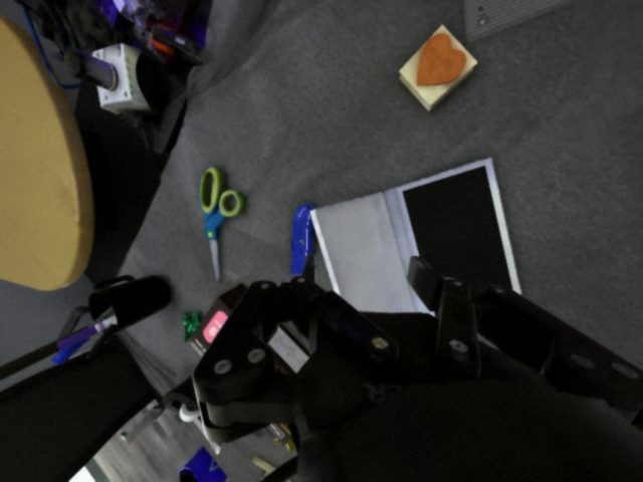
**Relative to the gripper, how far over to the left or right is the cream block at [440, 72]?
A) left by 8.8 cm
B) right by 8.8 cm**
B

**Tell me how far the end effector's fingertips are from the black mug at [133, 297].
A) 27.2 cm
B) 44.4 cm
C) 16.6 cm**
B

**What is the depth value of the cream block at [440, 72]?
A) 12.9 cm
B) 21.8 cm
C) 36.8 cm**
B

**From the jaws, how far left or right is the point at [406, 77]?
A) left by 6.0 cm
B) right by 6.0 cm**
B

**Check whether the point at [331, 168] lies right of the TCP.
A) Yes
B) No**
B

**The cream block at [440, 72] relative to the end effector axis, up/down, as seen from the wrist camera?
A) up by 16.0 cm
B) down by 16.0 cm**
A

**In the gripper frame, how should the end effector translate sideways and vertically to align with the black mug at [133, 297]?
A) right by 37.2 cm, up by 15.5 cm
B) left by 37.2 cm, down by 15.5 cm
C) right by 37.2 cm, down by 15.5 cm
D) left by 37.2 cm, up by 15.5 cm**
B

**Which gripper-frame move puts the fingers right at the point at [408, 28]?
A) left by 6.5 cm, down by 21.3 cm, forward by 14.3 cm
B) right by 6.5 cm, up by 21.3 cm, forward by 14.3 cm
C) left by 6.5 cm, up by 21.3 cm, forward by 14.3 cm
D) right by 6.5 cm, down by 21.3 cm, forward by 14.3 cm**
B

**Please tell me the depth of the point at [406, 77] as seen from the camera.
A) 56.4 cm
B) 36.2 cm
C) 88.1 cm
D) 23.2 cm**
D

